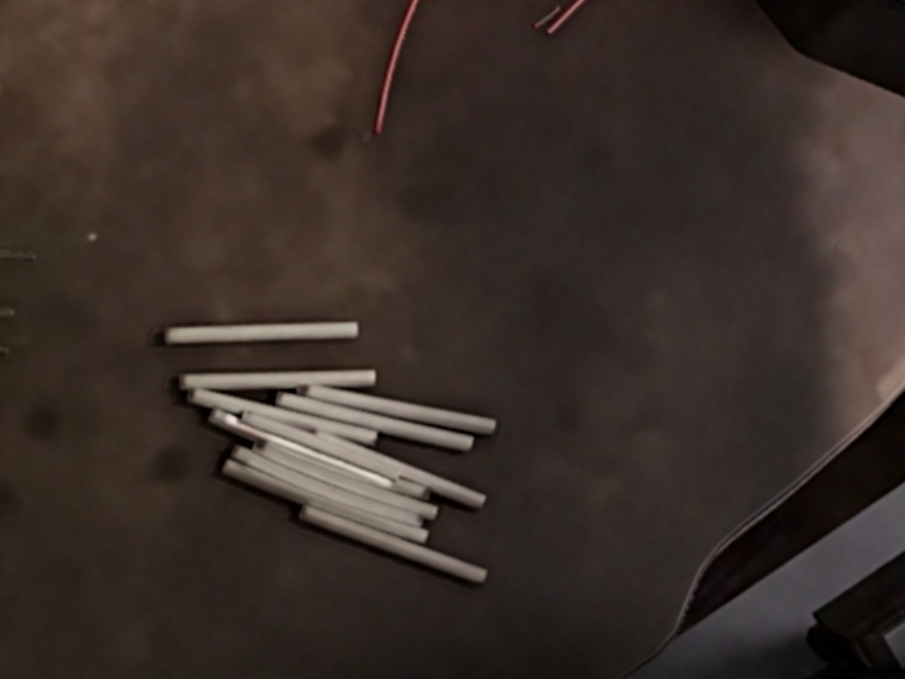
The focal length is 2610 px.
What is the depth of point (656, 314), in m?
0.866
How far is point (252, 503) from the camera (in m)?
0.871
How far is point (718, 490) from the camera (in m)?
0.857
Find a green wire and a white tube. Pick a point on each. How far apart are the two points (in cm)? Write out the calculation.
Green wire: at (31, 257), depth ≈ 88.6 cm
White tube: at (217, 417), depth ≈ 87.1 cm
Gap across the image ≈ 8.4 cm
Depth gap = 88.6 - 87.1 = 1.5 cm
Distance = √(gap across the image² + depth gap²) = √(8.4² + 1.5²) = 8.5 cm
